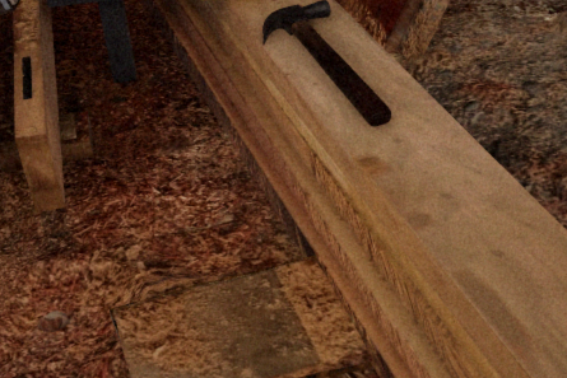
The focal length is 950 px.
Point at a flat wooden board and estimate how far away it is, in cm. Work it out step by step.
Position in the image: (228, 320)
Opposite edges: (127, 363), (346, 310)
Span in the image = √((346 - 127)² + (363 - 310)²) = 225 px
Real span ≈ 28.8 cm
Distance from the camera = focal length × real span / span in the image = 950 × 28.8 / 225 = 121.6 cm
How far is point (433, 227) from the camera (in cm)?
108.4
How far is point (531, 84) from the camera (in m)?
1.670
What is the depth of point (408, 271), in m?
1.145
